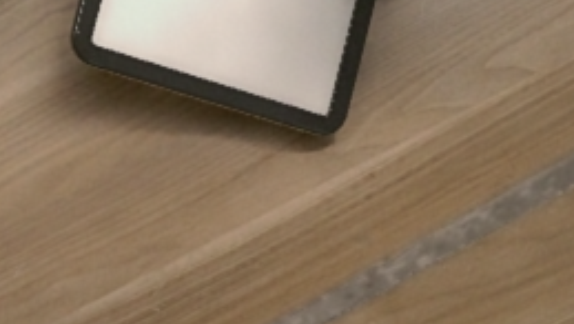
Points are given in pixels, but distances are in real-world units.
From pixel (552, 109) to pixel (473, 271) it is 5.4 in.
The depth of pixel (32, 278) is 38.4 in.
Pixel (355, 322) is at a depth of 39.3 in.
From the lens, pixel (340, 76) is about 38.9 in away.
